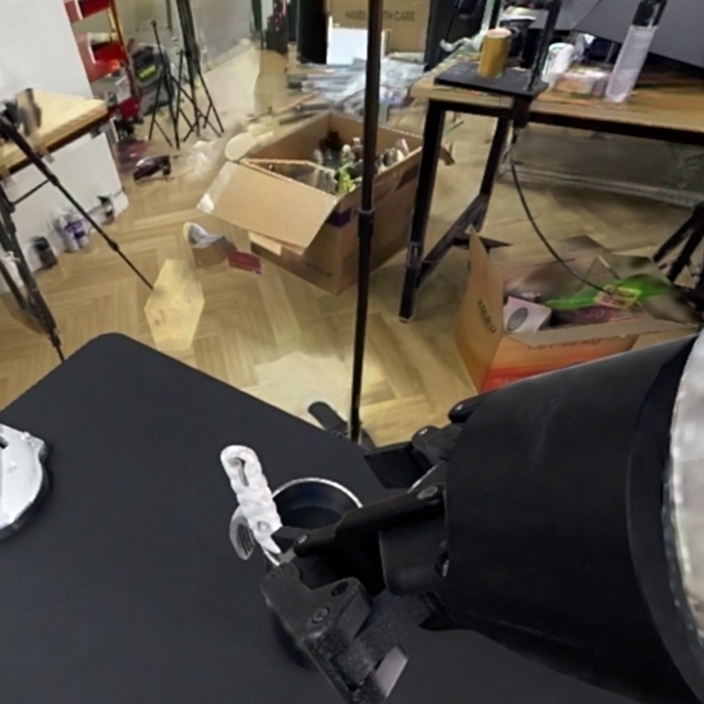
> What distance separates the spot at pixel (346,454) from the camera? (Unit: centimeters) Digits only.
69.4
> Which lies at the greater depth: the white mounting plate at (0,498) or the spot at pixel (93,624)?
white mounting plate at (0,498)
> Estimate, in the real 3D scene, the distance from the spot at pixel (189,532) to the spot at pixel (93,624). (Unit: centimeters) Digits only.
15.2
